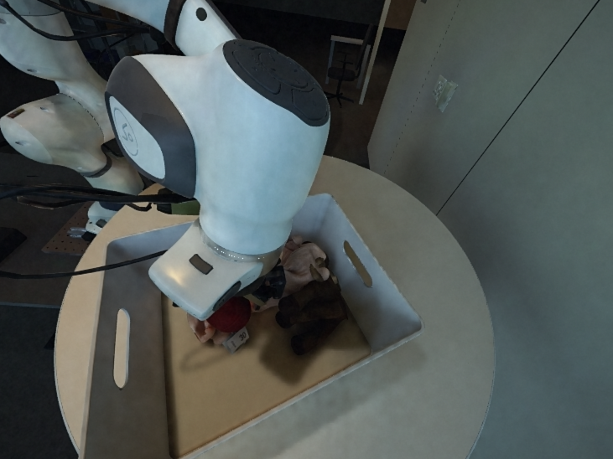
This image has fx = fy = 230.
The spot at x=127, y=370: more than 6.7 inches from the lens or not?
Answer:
Yes.
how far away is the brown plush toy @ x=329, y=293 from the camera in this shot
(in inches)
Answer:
About 16.6 inches.
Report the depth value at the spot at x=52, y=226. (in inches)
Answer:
About 29.8 inches.
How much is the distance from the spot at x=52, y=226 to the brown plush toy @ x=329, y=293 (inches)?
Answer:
Around 37.9 inches.
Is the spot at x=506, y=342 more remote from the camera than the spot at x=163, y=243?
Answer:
Yes.
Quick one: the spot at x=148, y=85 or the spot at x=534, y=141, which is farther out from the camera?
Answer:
The spot at x=534, y=141, I'd say.
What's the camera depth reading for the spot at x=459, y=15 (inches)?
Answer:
Depth: 51.0 inches.
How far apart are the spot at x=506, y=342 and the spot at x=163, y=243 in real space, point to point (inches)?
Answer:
Just about 38.1 inches.
